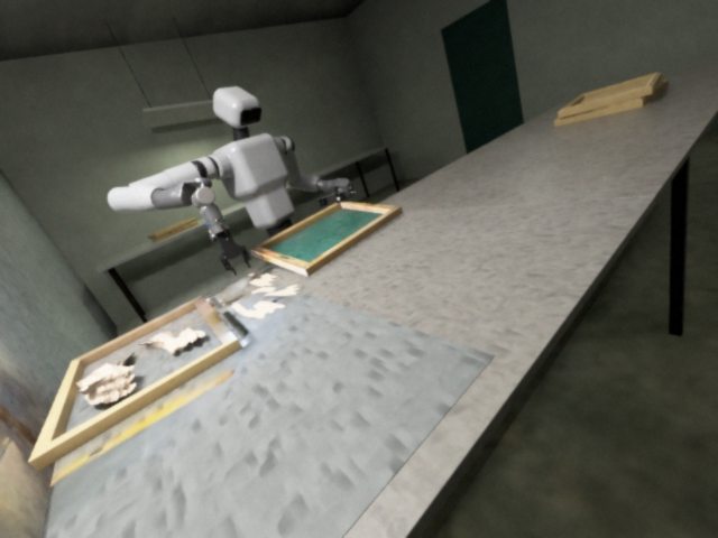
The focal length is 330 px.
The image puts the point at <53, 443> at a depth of 61.2 centimeters.
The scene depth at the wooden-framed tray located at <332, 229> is 135.0 centimeters.
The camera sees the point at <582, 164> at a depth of 112.6 centimeters.
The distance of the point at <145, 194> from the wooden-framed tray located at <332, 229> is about 65.4 centimeters.
